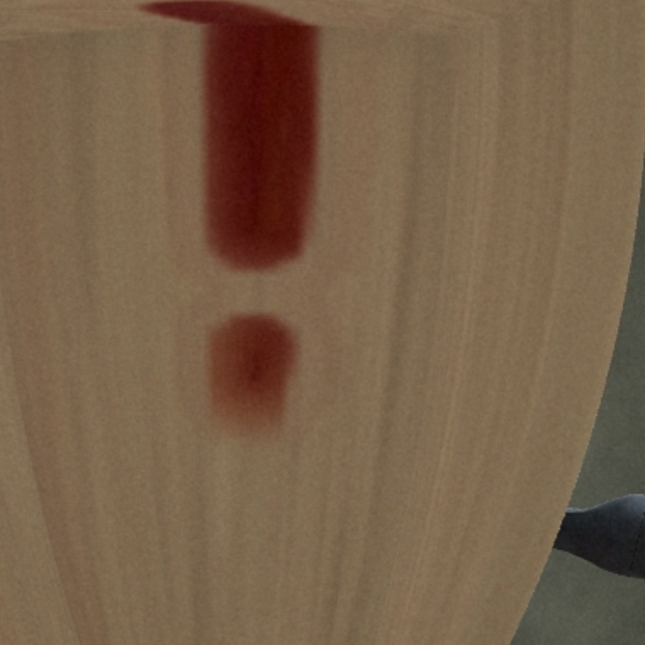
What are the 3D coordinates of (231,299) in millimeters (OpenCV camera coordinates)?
(-12, -3, 76)

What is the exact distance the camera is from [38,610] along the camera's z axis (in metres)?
0.08

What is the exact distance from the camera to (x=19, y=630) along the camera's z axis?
6.9 centimetres

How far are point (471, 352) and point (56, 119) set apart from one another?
60mm

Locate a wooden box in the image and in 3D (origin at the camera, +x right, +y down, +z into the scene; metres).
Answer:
(189, 387), at (-0.019, 0.010, 0.079)

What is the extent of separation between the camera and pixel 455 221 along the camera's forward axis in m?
0.07

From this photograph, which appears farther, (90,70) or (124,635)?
(124,635)

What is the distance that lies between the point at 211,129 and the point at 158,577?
0.08 metres

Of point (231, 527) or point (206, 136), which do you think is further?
point (231, 527)

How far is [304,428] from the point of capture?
84 millimetres

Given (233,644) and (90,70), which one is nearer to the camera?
(90,70)

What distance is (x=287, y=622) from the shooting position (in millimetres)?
101

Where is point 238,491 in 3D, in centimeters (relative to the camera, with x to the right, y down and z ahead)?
(-1.3, 2.7, 8.7)

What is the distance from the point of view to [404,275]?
7.8 cm

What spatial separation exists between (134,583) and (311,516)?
0.118ft

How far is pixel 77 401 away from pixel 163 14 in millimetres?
56

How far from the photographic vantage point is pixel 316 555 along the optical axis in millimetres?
94

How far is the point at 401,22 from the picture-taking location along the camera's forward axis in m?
0.06
